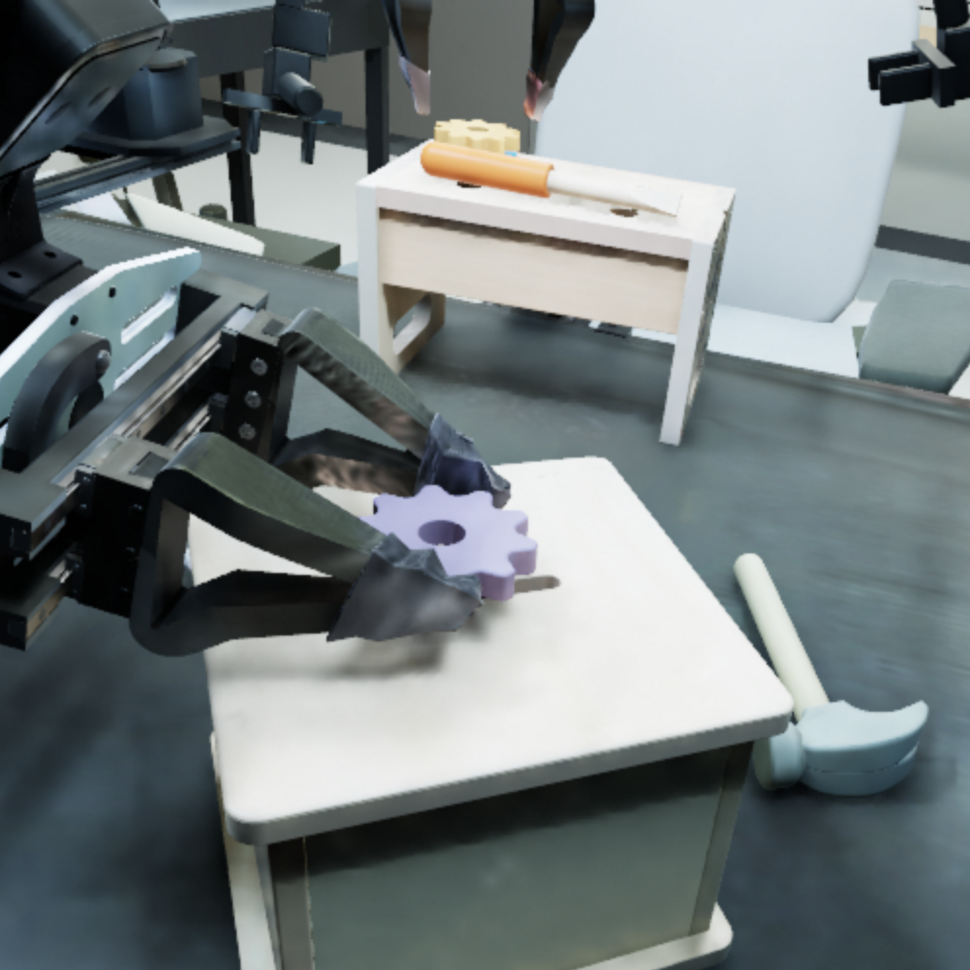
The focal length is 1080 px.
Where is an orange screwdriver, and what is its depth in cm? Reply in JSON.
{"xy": [542, 182], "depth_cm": 61.5}
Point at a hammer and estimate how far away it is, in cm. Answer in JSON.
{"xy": [816, 744], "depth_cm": 41.4}
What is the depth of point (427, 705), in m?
0.282
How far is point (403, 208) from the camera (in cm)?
61.3
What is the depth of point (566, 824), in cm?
29.7
